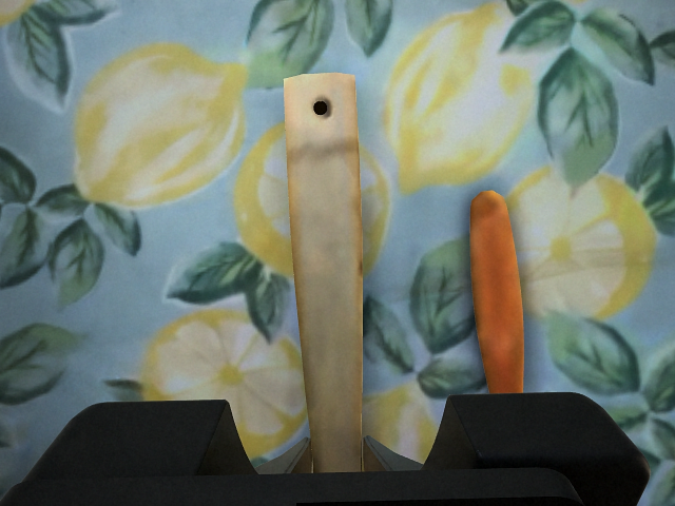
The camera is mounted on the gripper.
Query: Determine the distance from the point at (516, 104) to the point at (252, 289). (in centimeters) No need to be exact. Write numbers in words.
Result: Fifteen centimetres
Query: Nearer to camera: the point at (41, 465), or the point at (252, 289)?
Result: The point at (41, 465)
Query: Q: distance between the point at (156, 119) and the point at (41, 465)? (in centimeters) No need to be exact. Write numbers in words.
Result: Sixteen centimetres
